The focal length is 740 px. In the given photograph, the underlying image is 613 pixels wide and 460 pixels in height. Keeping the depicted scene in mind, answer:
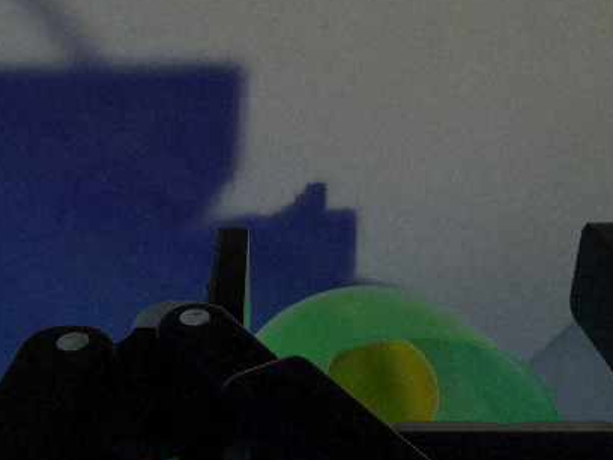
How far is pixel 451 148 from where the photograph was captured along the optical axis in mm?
338

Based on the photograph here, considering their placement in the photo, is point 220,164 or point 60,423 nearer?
point 60,423

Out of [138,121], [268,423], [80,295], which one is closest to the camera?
[268,423]

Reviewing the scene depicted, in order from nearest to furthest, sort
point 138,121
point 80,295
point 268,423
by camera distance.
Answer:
point 268,423 → point 138,121 → point 80,295

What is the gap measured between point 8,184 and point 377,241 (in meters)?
0.17

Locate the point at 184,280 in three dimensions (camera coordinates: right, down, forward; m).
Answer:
(-0.057, 0.023, 0.343)

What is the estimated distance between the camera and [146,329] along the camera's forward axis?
124mm

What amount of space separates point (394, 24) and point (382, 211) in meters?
0.09

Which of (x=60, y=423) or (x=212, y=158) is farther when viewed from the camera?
(x=212, y=158)

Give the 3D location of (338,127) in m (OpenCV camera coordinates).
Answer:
(0.014, -0.044, 0.322)

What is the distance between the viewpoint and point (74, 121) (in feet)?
0.98

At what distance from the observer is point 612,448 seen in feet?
0.31

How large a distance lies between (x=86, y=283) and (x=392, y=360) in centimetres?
14.3

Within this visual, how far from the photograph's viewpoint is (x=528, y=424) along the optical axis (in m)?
0.10

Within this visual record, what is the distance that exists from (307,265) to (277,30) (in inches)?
4.39

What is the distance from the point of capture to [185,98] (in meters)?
0.30

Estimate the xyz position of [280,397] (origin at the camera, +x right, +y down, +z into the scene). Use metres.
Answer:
(-0.003, 0.021, 0.092)

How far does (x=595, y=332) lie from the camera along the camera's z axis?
15.7 centimetres

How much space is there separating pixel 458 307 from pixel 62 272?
0.640ft

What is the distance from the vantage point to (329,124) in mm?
321

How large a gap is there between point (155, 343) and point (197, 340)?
0.01 m

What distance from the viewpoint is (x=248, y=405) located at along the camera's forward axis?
0.303 ft
